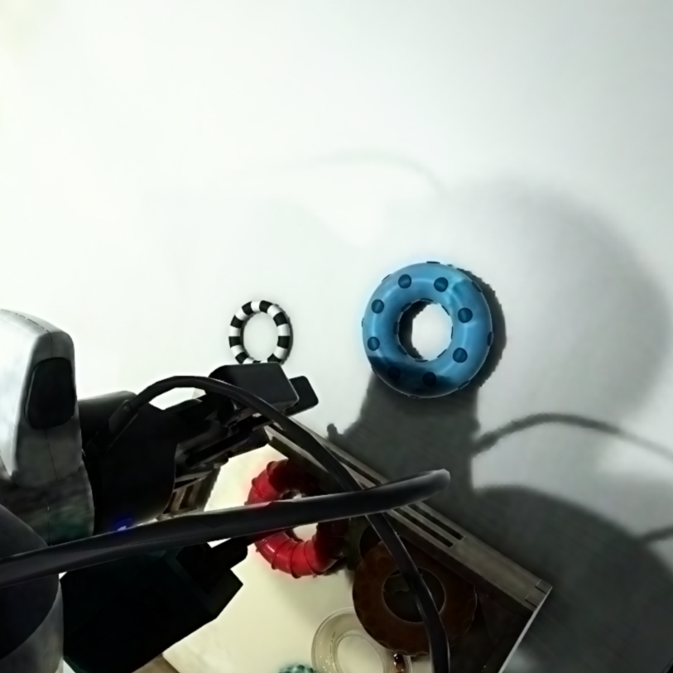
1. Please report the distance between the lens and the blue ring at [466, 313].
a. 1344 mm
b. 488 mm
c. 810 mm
b
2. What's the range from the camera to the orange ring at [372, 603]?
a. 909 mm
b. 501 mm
b
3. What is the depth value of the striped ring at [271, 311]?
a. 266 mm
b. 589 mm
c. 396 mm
b
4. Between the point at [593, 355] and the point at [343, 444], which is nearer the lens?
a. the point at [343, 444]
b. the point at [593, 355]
b
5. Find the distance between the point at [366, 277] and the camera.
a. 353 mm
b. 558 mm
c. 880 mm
b
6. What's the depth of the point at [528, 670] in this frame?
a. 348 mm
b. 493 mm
b
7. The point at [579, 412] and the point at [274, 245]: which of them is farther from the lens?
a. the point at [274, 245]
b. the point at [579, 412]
a
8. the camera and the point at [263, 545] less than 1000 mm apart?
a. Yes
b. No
a
